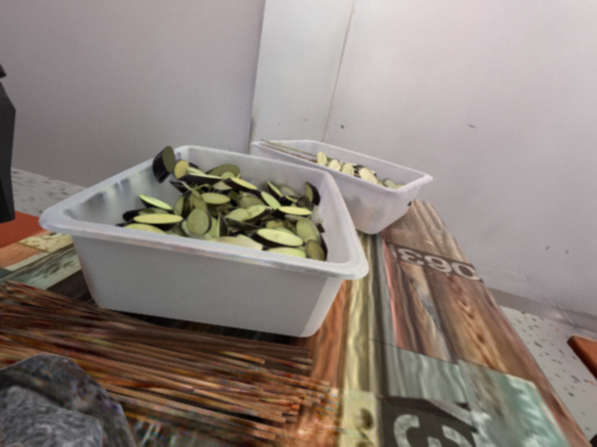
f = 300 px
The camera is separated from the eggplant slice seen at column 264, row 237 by 285 millimetres.
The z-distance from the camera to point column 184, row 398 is 194 millimetres.
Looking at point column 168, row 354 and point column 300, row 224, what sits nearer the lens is point column 168, row 354.
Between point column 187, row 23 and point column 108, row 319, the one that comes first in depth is point column 108, row 319.
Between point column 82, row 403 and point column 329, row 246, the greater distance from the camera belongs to point column 329, row 246.
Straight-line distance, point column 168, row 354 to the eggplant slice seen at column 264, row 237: 123 millimetres.
